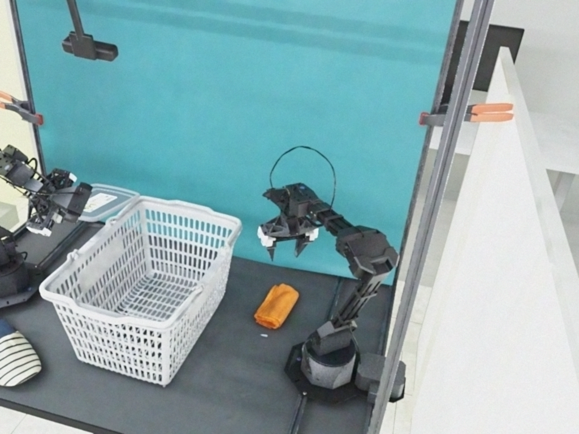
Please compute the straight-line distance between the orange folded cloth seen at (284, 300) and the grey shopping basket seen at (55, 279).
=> Approximately 0.62 m.
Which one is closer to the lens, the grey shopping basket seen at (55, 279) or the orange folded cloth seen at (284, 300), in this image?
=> Should be the grey shopping basket.
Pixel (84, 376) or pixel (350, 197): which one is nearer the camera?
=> Pixel (84, 376) is closer.
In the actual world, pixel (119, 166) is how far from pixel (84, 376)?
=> Approximately 0.69 m.
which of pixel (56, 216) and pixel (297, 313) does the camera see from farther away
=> I'd go with pixel (297, 313).
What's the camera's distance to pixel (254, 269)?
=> 1.75 m or so.
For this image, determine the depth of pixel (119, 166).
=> Its depth is about 1.76 m.
